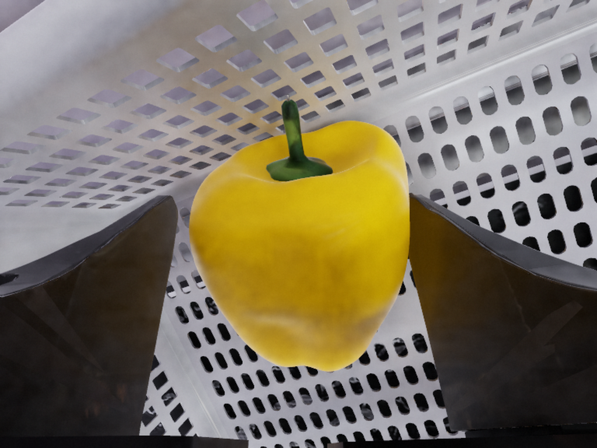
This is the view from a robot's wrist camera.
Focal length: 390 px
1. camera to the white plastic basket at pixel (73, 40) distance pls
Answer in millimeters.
about 74mm
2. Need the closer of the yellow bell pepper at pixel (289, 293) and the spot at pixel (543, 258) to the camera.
the spot at pixel (543, 258)
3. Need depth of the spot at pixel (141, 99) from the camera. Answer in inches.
about 4.0in
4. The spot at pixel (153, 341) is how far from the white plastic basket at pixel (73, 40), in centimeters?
about 9.1cm
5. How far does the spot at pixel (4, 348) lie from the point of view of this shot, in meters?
about 0.064m
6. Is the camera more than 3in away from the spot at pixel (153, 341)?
yes
